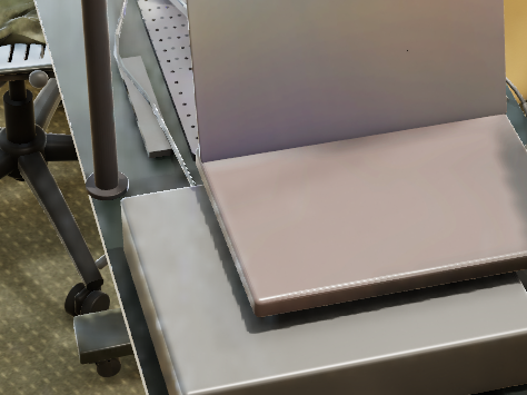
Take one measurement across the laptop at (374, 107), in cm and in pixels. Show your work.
True size ≈ 39.9 cm
Edge pixels: (197, 140), (505, 84)
Apparent size = √((505 − 197)² + (140 − 84)²) = 313 px
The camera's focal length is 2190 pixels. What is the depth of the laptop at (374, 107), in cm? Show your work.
Depth = focal length × true size / apparent size = 2190 × 39.9 / 313 = 279.2 cm
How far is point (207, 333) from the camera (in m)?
2.518
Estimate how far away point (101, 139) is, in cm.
279.0
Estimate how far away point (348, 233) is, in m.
2.589
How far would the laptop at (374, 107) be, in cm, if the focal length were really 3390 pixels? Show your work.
Depth = focal length × true size / apparent size = 3390 × 39.9 / 313 = 432.1 cm
